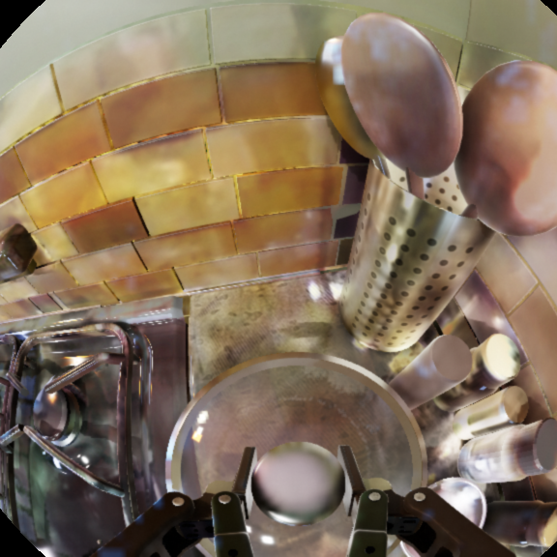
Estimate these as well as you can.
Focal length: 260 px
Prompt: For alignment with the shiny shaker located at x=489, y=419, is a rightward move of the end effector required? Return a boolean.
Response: True

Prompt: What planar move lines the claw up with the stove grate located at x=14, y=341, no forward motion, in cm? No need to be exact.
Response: Left: 41 centimetres, up: 1 centimetre.

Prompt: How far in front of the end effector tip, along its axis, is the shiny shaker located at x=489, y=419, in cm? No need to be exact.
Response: 3 centimetres.

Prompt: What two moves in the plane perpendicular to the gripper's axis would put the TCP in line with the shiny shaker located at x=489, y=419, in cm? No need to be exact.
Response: Shift 16 centimetres to the right and 2 centimetres down.

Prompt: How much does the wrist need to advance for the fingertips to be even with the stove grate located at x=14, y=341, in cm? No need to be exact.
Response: 9 centimetres.

